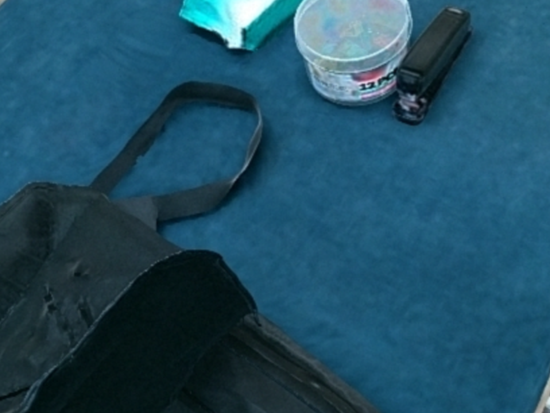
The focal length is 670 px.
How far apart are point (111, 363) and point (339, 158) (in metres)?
0.32

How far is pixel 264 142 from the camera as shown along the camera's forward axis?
25.42 inches

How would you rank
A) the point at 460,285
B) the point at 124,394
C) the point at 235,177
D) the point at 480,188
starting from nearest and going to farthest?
the point at 124,394
the point at 460,285
the point at 480,188
the point at 235,177

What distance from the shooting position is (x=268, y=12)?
70.0cm

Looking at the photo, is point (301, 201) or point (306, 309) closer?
point (306, 309)

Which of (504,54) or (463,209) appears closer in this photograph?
(463,209)

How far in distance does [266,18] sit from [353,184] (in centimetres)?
21.5

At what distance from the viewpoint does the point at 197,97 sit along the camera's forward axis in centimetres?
68.2

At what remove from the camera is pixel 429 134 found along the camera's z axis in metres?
0.61

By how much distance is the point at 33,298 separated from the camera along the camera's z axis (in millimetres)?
560

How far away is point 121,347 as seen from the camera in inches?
14.24

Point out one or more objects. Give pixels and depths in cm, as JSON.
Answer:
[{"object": "black stapler", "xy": [417, 100], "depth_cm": 62.1}]

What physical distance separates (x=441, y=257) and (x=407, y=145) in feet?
0.39

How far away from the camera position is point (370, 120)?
24.91 inches

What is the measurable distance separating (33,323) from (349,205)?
0.898ft

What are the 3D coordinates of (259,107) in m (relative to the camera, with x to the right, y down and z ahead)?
(-0.015, -0.098, 0.669)

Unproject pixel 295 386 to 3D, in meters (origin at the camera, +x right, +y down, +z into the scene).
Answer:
(0.016, 0.131, 0.490)

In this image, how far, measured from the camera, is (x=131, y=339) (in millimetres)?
362
